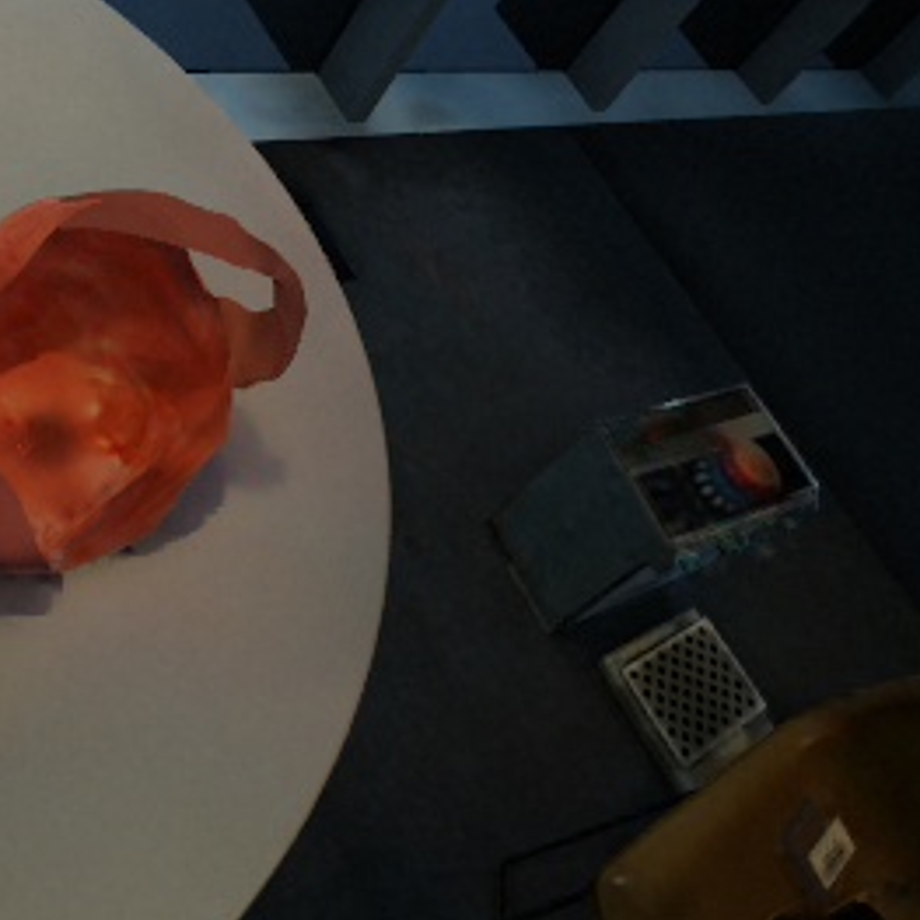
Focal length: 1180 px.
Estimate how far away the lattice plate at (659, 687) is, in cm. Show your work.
Real size: about 20.7 cm
Edge pixels: (663, 643), (725, 737)
Size in the image = sqrt((725 - 663)^2 + (737 - 643)^2) = 113 px
Depth = focal length * real size / size in the image = 1180 * 20.7 / 113 = 216.2 cm
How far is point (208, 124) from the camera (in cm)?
91.2
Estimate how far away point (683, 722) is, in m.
2.24
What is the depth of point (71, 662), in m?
0.60
